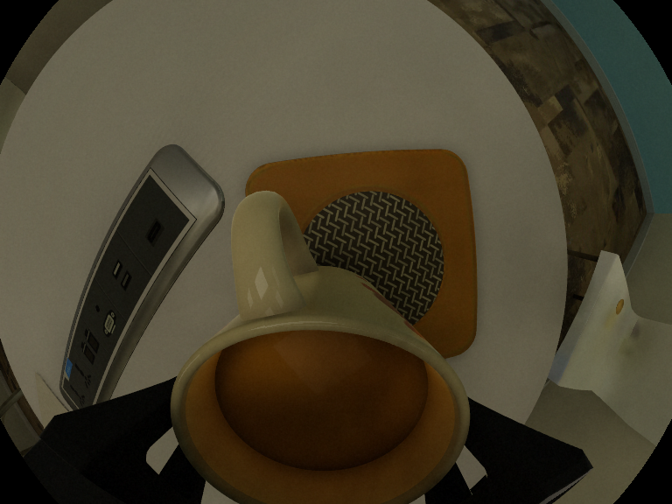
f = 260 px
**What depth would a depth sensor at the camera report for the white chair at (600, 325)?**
roughly 0.500 m

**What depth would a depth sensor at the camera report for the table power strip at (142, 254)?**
roughly 0.158 m

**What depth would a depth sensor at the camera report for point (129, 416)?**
roughly 0.039 m

